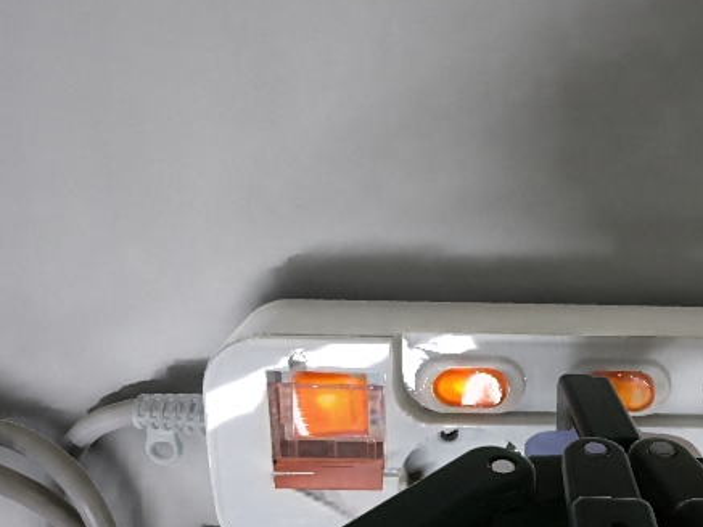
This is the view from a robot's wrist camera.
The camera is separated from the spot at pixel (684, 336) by 17.0 centimetres.
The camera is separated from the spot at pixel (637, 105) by 19.0 centimetres.
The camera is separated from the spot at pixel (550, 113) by 19.4 centimetres.
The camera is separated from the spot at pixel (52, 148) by 21.8 centimetres.
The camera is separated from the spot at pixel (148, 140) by 21.3 centimetres.
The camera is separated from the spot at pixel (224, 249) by 21.8 centimetres.
